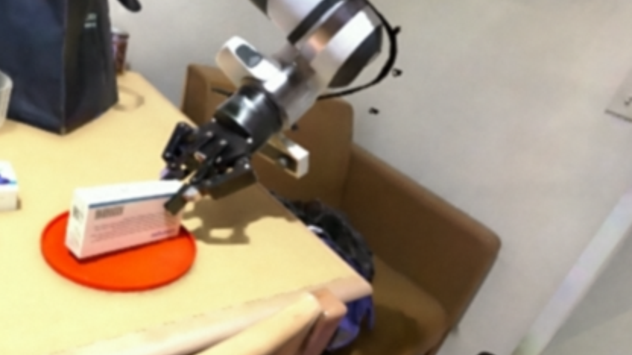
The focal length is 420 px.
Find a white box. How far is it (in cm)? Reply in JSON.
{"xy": [126, 207], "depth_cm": 43.6}
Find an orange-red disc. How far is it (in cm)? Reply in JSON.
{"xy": [152, 257], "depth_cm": 47.6}
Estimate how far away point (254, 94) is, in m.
0.516
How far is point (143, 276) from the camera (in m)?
0.443
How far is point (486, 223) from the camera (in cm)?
124.2
